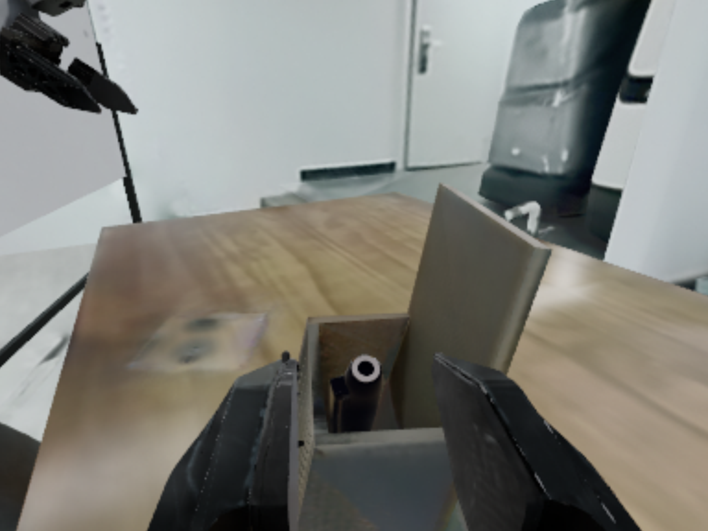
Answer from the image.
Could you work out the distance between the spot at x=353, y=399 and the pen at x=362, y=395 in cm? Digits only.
0.4

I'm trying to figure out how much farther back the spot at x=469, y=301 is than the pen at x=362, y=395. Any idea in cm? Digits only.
3.1

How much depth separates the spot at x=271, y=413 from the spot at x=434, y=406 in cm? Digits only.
8.4

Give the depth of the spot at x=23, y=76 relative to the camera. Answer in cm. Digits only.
37.0

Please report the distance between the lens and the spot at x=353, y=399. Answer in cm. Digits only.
10.4

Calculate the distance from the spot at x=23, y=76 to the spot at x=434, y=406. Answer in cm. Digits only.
45.6

